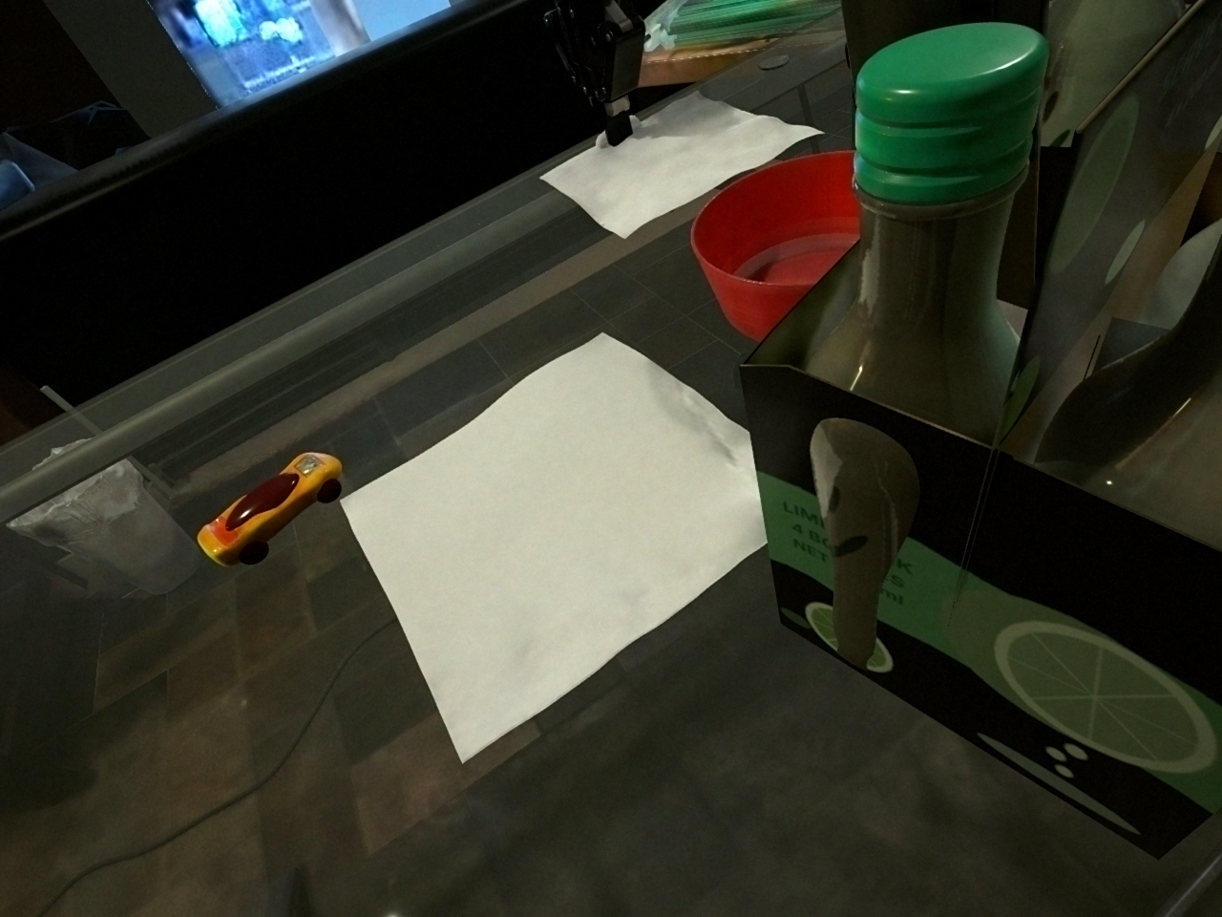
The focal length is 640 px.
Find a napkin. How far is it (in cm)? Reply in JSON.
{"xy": [477, 547], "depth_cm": 27.3}
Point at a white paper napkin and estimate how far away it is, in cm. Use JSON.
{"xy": [642, 177], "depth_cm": 48.0}
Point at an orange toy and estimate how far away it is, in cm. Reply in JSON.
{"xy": [262, 515], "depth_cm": 30.1}
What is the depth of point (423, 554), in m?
0.278
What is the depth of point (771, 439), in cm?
15.2
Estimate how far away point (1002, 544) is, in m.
0.122
